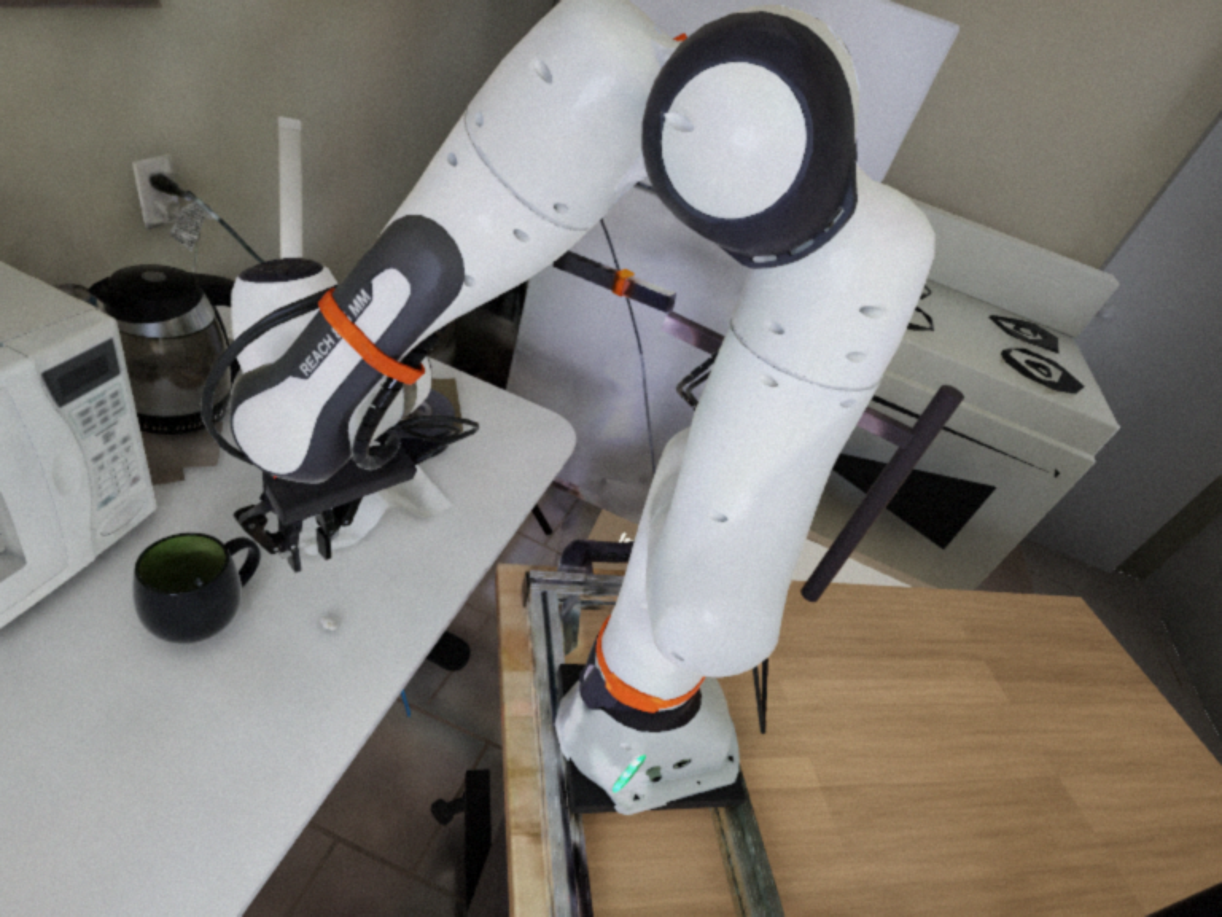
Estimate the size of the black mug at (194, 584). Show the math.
True size: about 12.4 cm
Opposite edges: (189, 644), (199, 533)
Size in pixels = sqrt((199 - 189)^2 + (644 - 533)^2) = 111 px
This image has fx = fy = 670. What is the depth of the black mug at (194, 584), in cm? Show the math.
Depth = focal length * true size / size in pixels = 670 * 12.4 / 111 = 74.8 cm
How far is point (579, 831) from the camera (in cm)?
69.8
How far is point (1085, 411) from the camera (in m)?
1.625
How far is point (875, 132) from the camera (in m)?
1.398
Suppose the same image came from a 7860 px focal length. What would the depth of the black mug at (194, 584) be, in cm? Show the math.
Depth = focal length * true size / size in pixels = 7860 * 12.4 / 111 = 878.1 cm
